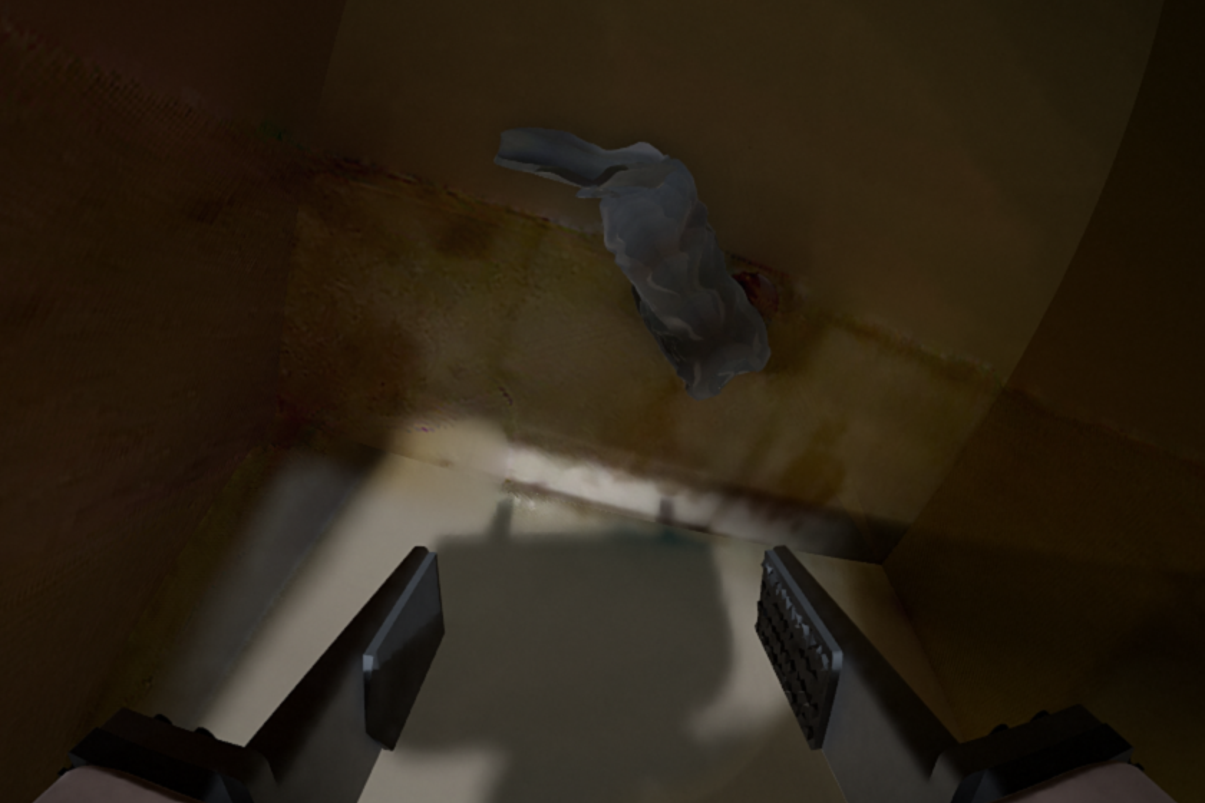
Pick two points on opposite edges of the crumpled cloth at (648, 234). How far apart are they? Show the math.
Actual size ≈ 13.4 cm
Edge pixels: (562, 130), (760, 369)
Size in the image = √((760 - 562)² + (369 - 130)²) = 310 px
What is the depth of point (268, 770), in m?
0.056
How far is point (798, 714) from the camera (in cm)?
10.4
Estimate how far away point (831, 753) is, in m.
0.090
